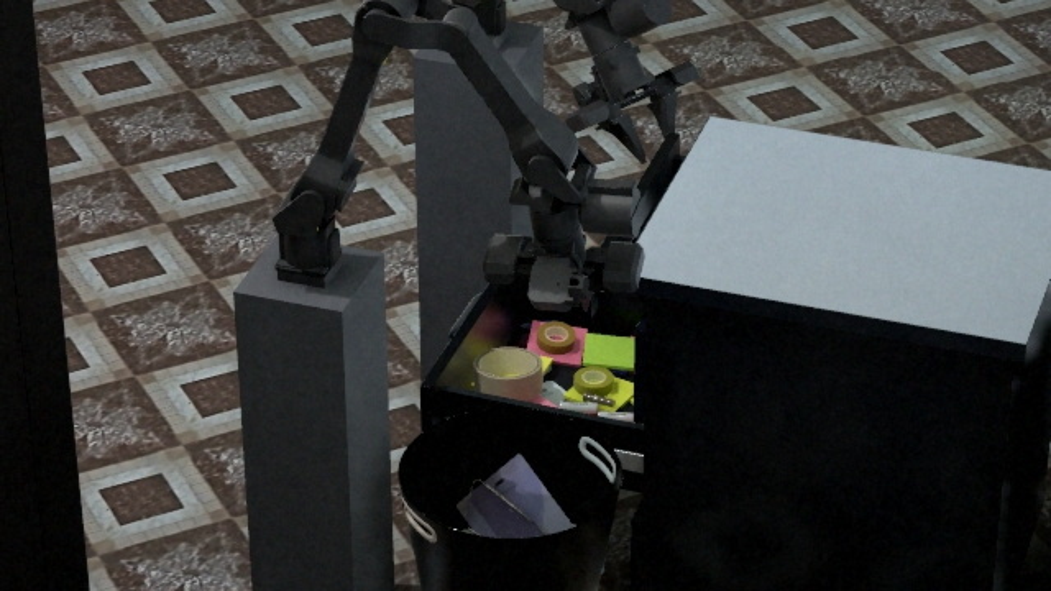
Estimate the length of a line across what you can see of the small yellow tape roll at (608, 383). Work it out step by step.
True span ≈ 5.3 cm
Edge pixels: (573, 381), (613, 381)
Apparent span = 613 − 573 = 40 px
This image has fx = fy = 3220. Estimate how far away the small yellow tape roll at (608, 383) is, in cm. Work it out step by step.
Distance from the camera = focal length × true span ÷ apparent span = 3220 × 5.3 ÷ 40 = 426.6 cm
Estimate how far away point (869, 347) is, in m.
3.841
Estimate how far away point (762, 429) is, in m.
3.954
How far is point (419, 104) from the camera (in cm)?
439.6
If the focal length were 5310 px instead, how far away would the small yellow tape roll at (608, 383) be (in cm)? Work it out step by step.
Distance from the camera = focal length × true span ÷ apparent span = 5310 × 5.3 ÷ 40 = 703.6 cm
